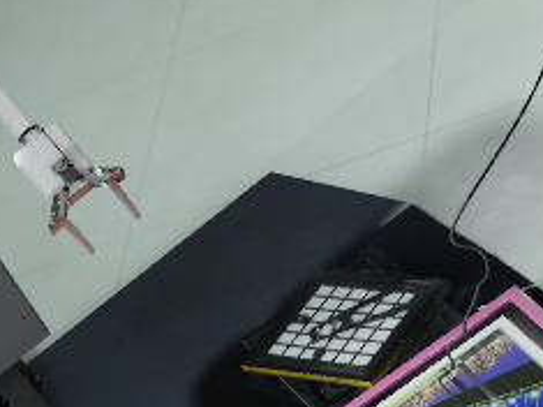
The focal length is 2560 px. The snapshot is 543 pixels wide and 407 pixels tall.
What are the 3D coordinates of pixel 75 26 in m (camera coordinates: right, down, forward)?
(-0.425, -0.383, 5.525)

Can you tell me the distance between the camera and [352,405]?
153.15 inches

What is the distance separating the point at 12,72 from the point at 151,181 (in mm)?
769

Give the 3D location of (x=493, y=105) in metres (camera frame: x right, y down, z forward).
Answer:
(0.386, -0.171, 4.484)

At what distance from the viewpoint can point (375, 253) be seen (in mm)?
4271

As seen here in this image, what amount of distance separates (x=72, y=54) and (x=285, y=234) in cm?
111.7

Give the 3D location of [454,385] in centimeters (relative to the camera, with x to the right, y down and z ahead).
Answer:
(27.1, 27.0, 382.0)

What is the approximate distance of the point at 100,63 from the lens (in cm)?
532.9

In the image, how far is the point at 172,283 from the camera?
14.831 ft

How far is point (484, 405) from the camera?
12.298 feet

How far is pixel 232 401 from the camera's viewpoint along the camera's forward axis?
4.153m

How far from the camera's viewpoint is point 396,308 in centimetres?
407.1

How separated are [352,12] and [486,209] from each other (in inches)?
33.71

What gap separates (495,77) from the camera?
4.552 m

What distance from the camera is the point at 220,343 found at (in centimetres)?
430.0
